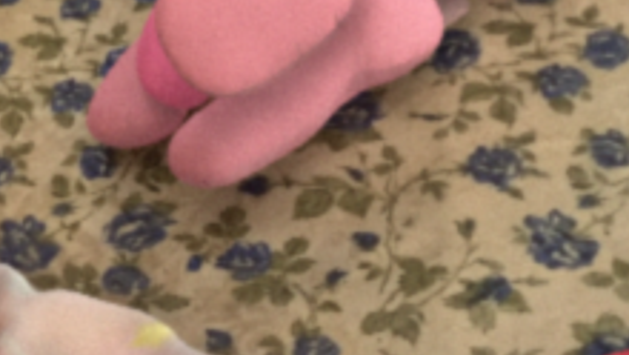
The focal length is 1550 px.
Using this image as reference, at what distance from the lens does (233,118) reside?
608 mm

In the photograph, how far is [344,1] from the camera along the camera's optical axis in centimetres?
61.8

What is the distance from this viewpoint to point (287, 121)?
0.614m

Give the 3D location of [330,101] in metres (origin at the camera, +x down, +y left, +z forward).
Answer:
(-0.031, -0.007, 0.633)

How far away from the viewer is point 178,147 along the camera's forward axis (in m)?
0.612

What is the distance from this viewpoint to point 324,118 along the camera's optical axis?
0.635m

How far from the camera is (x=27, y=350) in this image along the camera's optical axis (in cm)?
56.8

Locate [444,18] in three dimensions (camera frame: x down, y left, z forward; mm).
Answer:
(-68, -56, 665)

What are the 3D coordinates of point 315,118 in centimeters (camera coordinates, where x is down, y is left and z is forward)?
(-2.4, -0.1, 62.7)

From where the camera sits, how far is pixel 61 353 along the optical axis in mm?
567

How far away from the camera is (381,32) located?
2.080 feet

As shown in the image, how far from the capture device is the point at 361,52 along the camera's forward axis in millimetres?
634
